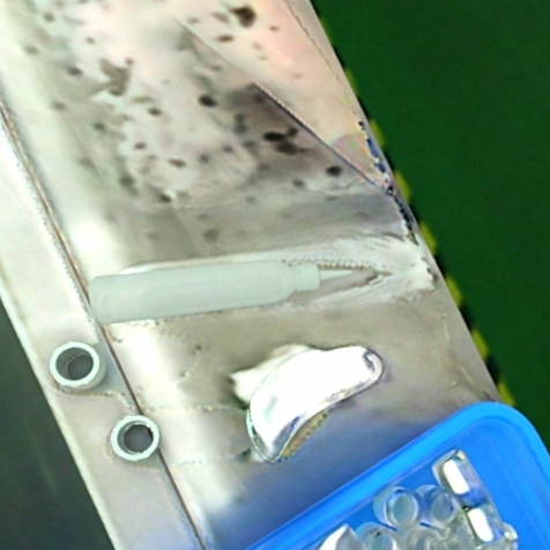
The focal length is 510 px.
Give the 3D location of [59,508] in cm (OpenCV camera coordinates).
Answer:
(-12.0, 13.9, 30.9)

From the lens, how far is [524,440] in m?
0.320

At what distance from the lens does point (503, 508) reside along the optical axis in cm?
32.7

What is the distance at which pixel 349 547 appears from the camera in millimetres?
272

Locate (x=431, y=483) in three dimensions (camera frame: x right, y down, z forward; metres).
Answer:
(0.110, 0.147, 0.327)

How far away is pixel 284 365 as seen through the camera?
342mm

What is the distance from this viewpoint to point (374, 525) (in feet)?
0.980

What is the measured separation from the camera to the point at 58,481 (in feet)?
1.030

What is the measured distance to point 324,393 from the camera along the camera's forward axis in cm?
33.3

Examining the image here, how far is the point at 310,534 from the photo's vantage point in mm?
287
